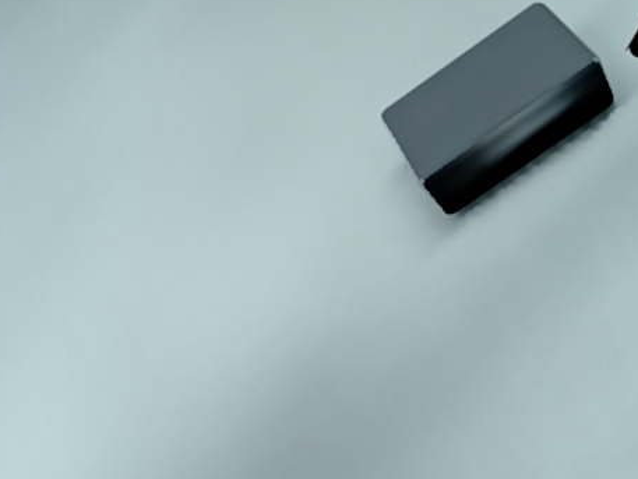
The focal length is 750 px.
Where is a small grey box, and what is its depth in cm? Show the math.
Pixel: (480, 123)
Edges: (408, 167), (586, 44)
Apparent size = √((586 − 408)² + (167 − 44)²) = 216 px
True size ≈ 9.8 cm
Depth = focal length × true size / apparent size = 750 × 9.8 / 216 = 34.0 cm
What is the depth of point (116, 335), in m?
0.433
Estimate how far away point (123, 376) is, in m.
0.413
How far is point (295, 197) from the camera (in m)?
0.425
